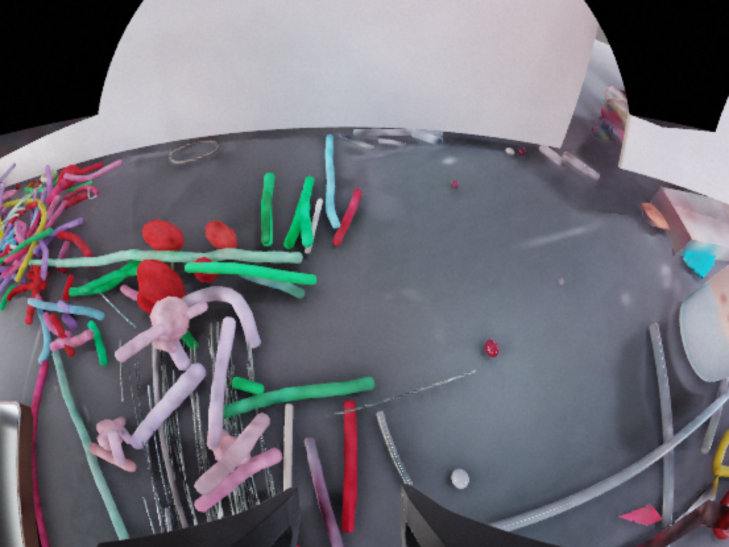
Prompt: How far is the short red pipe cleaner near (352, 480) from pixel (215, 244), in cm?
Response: The estimated distance from pixel (215, 244) to the short red pipe cleaner near (352, 480) is 15.2 cm.

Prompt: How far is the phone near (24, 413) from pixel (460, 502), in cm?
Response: The estimated distance from pixel (460, 502) to the phone near (24, 413) is 29.3 cm.

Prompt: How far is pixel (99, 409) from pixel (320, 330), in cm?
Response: The estimated distance from pixel (320, 330) to pixel (99, 409) is 16.0 cm.

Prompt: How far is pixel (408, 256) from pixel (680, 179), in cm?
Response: The estimated distance from pixel (680, 179) to pixel (408, 256) is 27.7 cm.

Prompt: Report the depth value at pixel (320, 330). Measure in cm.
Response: Pixel (320, 330) sits 18.1 cm from the camera.

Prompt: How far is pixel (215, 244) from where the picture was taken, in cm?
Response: The photo places pixel (215, 244) at a depth of 18.2 cm.

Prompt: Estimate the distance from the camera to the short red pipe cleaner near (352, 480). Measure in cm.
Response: The distance between the lens and the short red pipe cleaner near (352, 480) is 13.5 cm.

